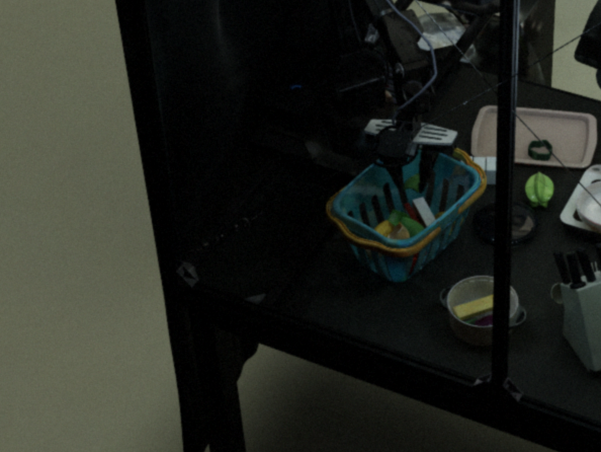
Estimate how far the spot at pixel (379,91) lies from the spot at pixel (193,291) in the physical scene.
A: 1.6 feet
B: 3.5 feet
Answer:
A: 1.6 feet
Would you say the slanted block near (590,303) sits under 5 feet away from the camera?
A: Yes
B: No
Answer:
B: No
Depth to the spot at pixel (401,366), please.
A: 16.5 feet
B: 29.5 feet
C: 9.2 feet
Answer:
C: 9.2 feet
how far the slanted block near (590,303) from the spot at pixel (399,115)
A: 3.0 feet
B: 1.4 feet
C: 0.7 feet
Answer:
B: 1.4 feet
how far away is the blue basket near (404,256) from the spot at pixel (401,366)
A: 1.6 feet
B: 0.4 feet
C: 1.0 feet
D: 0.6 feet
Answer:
D: 0.6 feet
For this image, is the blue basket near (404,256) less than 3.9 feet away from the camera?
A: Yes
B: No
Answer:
B: No
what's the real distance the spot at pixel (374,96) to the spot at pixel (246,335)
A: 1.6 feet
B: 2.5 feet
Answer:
A: 1.6 feet
